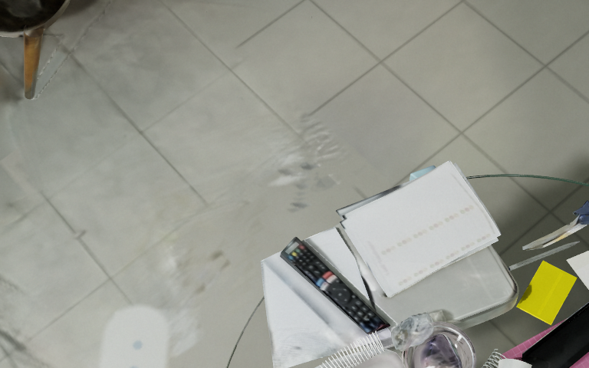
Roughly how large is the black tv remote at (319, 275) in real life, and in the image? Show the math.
Physical size: about 20.1 cm
Edges: (287, 245), (378, 331)
Size in the image = sqrt((378 - 287)^2 + (331 - 245)^2) = 125 px
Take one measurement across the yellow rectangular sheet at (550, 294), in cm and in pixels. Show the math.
Physical size: about 6.0 cm
Edges: (530, 283), (564, 302)
Size in the image = sqrt((564 - 530)^2 + (302 - 283)^2) = 39 px
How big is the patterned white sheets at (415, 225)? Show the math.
Physical size: about 21.6 cm
Edges: (360, 254), (477, 194)
Size in the image = sqrt((477 - 360)^2 + (254 - 194)^2) = 131 px
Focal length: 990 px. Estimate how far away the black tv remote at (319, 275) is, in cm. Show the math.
Depth = focal length * physical size / size in the image = 990 * 20.1 / 125 = 159.2 cm
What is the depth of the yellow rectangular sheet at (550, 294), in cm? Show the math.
Depth = focal length * physical size / size in the image = 990 * 6.0 / 39 = 152.3 cm
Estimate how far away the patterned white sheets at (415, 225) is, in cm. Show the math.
Depth = focal length * physical size / size in the image = 990 * 21.6 / 131 = 163.2 cm
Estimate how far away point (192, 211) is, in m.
2.550
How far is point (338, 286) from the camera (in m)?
1.547
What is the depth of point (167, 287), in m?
2.453
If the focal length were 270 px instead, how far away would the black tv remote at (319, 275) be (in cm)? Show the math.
Depth = focal length * physical size / size in the image = 270 * 20.1 / 125 = 43.4 cm
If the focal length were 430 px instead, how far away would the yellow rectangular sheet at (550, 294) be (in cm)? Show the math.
Depth = focal length * physical size / size in the image = 430 * 6.0 / 39 = 66.2 cm
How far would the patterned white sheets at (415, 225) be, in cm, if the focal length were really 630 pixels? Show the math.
Depth = focal length * physical size / size in the image = 630 * 21.6 / 131 = 103.9 cm
